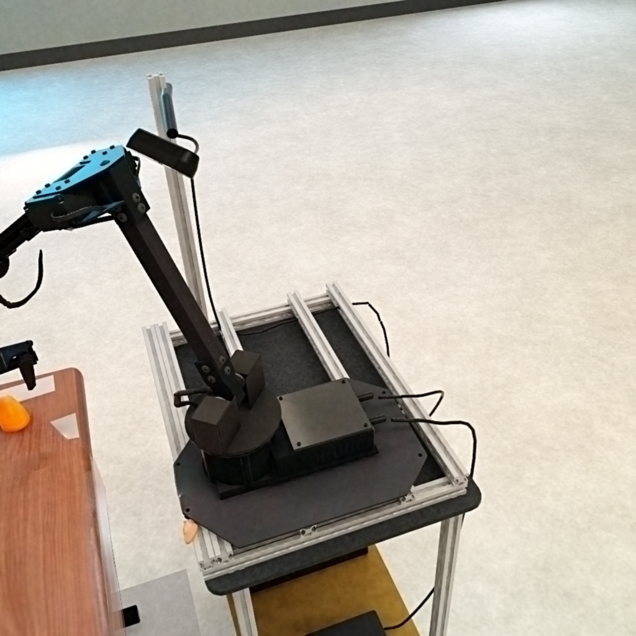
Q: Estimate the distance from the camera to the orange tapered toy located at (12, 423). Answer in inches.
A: 34.3 in.
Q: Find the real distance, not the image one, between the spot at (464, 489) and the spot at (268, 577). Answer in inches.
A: 9.9 in.
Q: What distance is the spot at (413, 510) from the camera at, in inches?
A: 30.7 in.
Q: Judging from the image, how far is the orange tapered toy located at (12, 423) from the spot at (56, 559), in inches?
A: 8.8 in.
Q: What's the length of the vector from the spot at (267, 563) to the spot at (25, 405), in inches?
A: 16.4 in.
